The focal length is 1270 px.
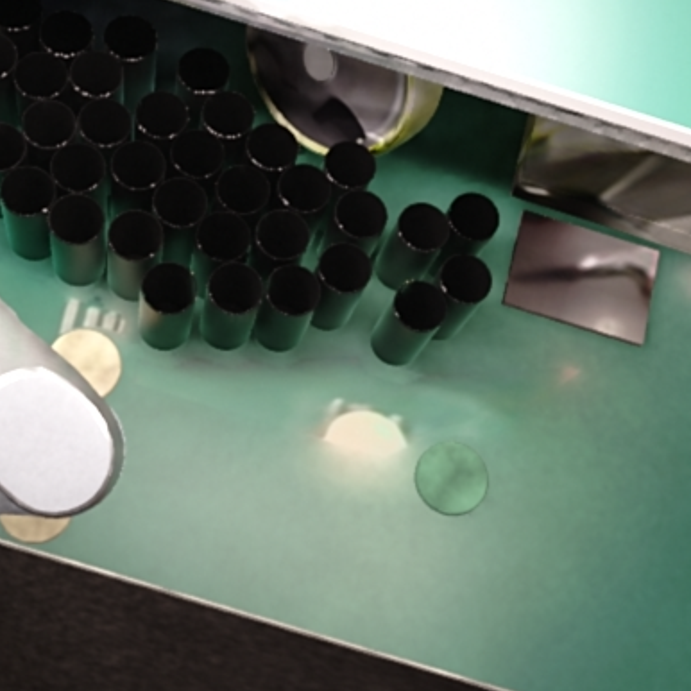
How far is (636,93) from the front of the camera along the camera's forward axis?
101.6 cm

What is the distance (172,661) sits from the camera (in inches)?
82.16

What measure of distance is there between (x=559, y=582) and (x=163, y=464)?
1.363 feet

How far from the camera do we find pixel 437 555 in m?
1.279

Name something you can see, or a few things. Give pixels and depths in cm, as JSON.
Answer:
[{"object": "flat rectangular sheet", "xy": [575, 272], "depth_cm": 138.8}, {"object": "sleeve", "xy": [280, 305], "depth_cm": 132.5}]

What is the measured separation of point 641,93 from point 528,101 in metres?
0.090

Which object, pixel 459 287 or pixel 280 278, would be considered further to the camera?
pixel 459 287

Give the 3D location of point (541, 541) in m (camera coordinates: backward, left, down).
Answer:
(-1.303, -0.199, 0.199)

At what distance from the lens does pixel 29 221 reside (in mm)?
1196

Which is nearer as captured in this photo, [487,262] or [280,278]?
[280,278]

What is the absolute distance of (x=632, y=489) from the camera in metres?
1.337

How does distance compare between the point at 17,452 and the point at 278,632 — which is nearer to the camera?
the point at 17,452

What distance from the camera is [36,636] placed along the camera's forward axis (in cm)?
206.1

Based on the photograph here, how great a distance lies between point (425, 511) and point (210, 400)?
24.5 centimetres

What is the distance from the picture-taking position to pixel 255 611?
1.231 meters

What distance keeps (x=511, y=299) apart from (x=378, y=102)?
0.263 m

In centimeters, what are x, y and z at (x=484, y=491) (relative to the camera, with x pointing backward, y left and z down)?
(-129.9, -14.1, 14.8)

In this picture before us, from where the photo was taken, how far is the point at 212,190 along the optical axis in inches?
50.10
